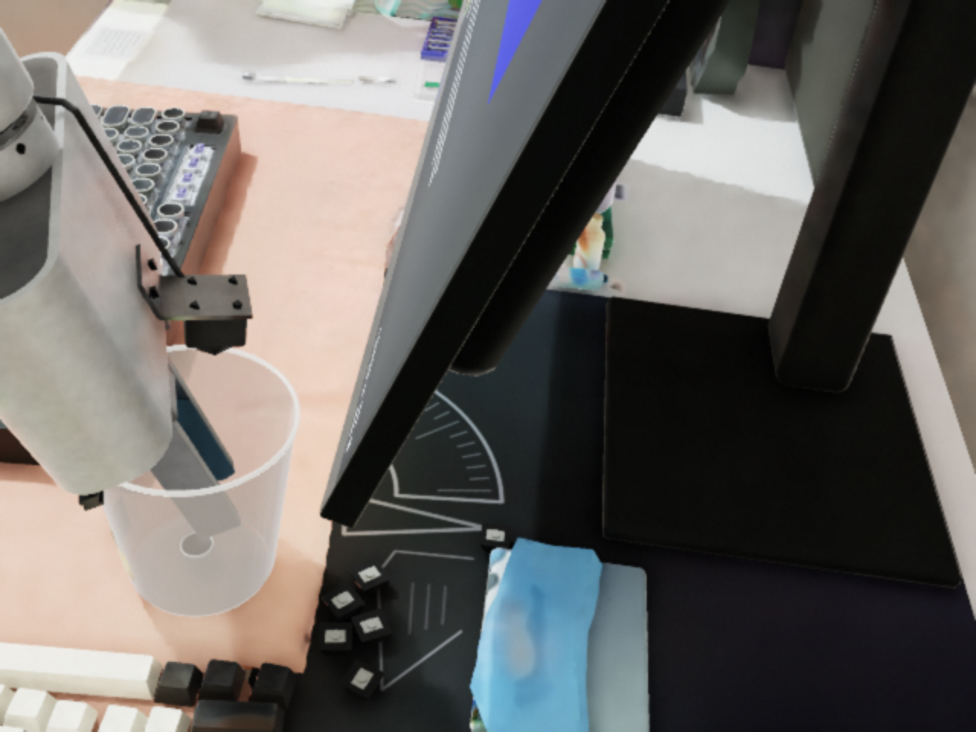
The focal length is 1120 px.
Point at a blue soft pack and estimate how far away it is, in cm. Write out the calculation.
Pixel: (505, 679)
Endpoints: (482, 633), (586, 641)
Size in the image = √((586 - 482)² + (641 - 633)²) = 104 px
Physical size ≈ 4.7 cm
Distance from the camera = focal length × physical size / size in the image = 1120 × 4.7 / 104 = 50.6 cm
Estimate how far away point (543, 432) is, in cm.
63.9
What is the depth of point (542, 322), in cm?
71.6
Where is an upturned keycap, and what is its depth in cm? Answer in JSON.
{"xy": [356, 680], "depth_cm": 49.3}
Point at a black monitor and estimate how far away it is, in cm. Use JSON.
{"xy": [720, 406], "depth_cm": 65.7}
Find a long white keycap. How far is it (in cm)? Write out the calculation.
Pixel: (77, 674)
Endpoints: (78, 693), (81, 649)
Size in the image = √((81 - 78)² + (693 - 649)²) = 44 px
Physical size ≈ 1.8 cm
Distance from the camera = focal length × physical size / size in the image = 1120 × 1.8 / 44 = 45.8 cm
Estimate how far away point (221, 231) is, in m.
0.75
